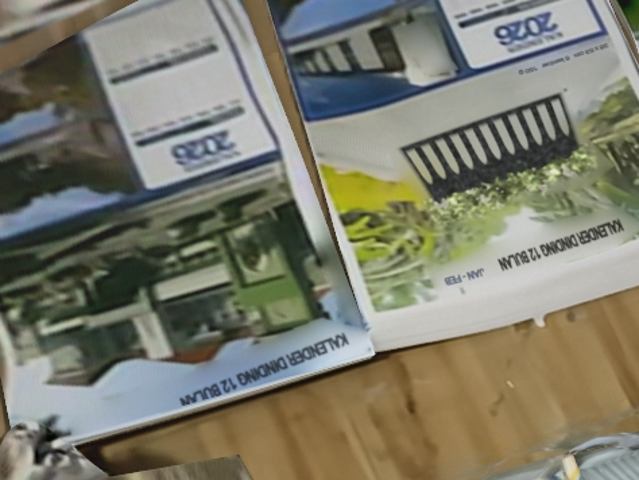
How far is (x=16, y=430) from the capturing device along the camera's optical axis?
4322 mm

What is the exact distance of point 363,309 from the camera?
438.5 cm

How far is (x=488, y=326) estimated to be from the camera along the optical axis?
4.407 metres

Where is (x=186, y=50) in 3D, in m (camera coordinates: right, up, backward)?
(-0.188, 0.268, -4.651)

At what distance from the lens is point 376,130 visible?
4.541m

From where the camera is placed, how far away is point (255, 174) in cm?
453.0

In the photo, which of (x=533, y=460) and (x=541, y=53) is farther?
(x=541, y=53)

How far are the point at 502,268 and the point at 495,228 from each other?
6.4cm

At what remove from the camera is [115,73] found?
4635 millimetres

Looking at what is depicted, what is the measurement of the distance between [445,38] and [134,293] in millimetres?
584

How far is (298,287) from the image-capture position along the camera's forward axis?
4430 millimetres

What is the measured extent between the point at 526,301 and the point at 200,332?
1.443 feet

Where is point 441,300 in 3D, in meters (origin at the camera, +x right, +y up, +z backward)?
(0.163, -0.080, -4.394)

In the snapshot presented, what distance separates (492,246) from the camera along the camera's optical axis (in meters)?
4.436

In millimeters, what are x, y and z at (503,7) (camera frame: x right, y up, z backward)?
(260, 329, -4640)

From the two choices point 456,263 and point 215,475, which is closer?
point 215,475

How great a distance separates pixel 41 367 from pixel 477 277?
0.598m

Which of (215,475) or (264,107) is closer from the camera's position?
(215,475)

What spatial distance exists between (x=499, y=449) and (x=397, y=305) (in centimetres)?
24.2

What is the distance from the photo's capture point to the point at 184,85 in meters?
4.619

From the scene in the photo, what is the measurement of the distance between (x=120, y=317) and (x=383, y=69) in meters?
0.525
